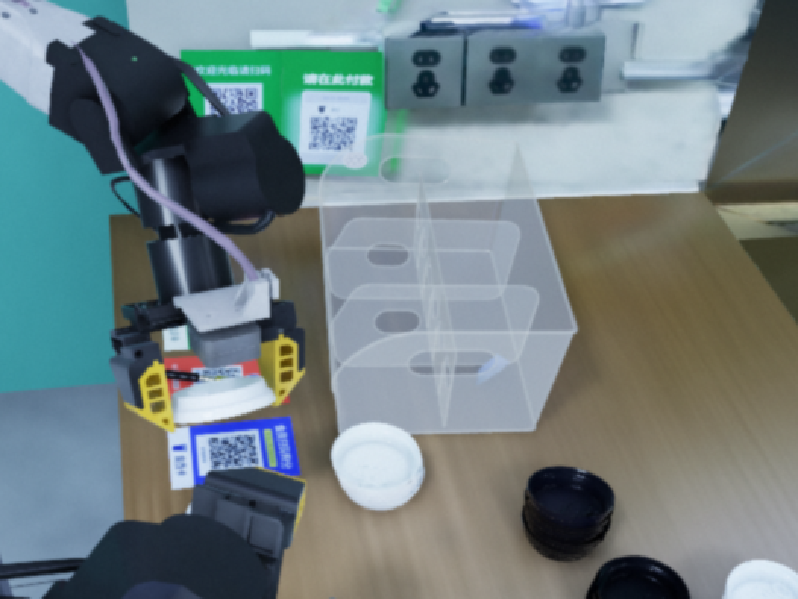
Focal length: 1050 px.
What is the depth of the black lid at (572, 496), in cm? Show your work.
Actual size ≈ 8.0 cm
Endpoints: (529, 496), (614, 496)
Size in pixels = 614 - 529 = 85 px
Depth = focal length · actual size / size in pixels = 1050 · 8.0 / 85 = 98.8 cm
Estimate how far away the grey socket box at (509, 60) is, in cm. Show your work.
Actual size ≈ 26.4 cm
Endpoints: (382, 66), (603, 57)
Size in pixels = √((603 - 382)² + (66 - 57)²) = 221 px
Depth = focal length · actual size / size in pixels = 1050 · 26.4 / 221 = 125.4 cm
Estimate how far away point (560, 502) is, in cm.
97.9
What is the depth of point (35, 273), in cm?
221.9
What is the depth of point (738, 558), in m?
1.022
